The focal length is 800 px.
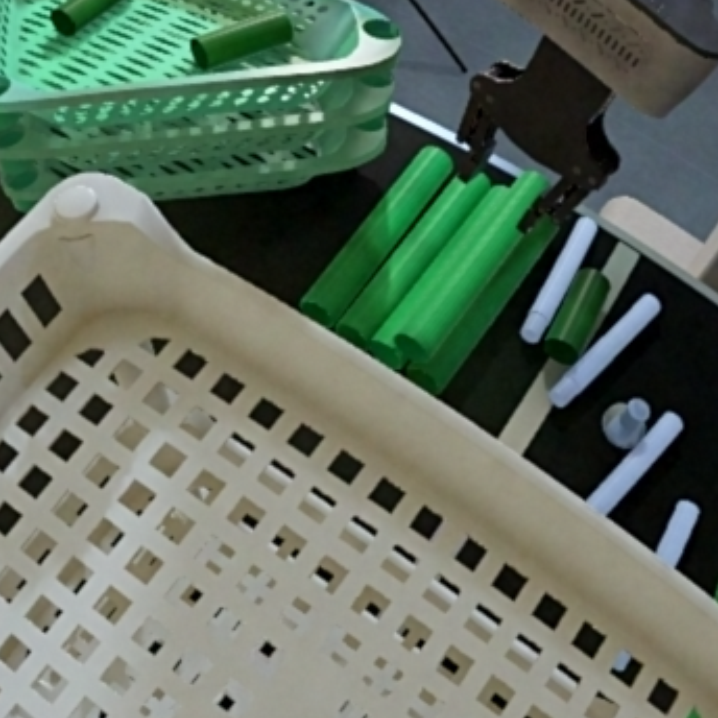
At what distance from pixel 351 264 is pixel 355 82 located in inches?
5.75

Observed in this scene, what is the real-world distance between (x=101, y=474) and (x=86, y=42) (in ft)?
1.508

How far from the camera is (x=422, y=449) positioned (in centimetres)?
21.9

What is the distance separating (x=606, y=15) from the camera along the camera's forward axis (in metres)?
0.260

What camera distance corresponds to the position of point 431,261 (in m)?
0.630

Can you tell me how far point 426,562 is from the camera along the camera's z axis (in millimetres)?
212

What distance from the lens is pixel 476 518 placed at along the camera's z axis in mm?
219

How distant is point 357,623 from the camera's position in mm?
202

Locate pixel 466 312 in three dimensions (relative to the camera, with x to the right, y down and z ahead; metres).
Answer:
(0.081, -0.036, 0.601)

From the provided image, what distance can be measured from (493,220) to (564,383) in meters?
0.135

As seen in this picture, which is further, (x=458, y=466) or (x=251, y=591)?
(x=251, y=591)

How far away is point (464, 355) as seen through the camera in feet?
1.945

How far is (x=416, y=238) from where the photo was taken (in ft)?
2.067

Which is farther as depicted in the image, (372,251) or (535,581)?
(372,251)

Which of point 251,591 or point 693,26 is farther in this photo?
point 251,591

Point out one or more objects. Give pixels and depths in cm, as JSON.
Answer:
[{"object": "long green rod", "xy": [489, 259], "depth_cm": 59.9}, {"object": "short green rod", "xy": [568, 318], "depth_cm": 60.8}]

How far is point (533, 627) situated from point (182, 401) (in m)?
0.118

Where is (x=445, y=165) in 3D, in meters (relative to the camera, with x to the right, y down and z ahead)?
(0.077, -0.167, 0.677)
